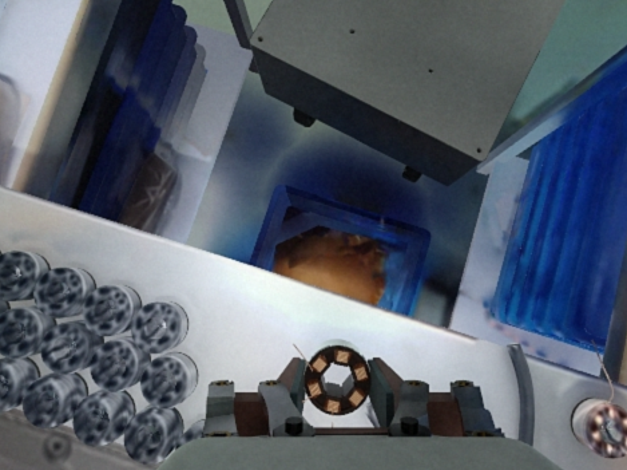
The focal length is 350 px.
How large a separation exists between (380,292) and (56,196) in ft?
2.69

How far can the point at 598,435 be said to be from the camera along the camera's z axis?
22.2 cm

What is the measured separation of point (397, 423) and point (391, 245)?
101.0cm

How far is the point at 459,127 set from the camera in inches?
28.15

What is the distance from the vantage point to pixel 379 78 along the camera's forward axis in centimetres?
73.4

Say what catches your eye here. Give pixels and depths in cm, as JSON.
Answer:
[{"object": "blue trays", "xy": [161, 18], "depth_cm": 74.6}, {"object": "wound stator", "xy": [354, 387], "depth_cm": 17.5}, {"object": "blue bin", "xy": [285, 213], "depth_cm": 109.7}]

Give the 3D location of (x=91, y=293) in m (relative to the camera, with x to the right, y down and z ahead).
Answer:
(-0.153, 0.041, 0.245)

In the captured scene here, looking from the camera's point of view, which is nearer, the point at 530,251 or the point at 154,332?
the point at 154,332

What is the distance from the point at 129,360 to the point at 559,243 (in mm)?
795

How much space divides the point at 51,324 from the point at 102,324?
4.4cm

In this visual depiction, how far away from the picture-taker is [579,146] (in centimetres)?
73.3

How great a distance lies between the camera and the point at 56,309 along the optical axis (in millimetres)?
244

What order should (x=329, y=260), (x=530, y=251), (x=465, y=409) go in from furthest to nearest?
(x=329, y=260) → (x=530, y=251) → (x=465, y=409)

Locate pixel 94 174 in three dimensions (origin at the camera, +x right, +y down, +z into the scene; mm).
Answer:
(-432, -118, 706)

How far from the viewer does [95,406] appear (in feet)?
0.77

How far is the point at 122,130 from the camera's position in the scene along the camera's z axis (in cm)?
75.4

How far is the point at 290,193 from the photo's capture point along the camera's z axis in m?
0.95

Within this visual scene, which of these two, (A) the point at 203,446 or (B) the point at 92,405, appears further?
(B) the point at 92,405
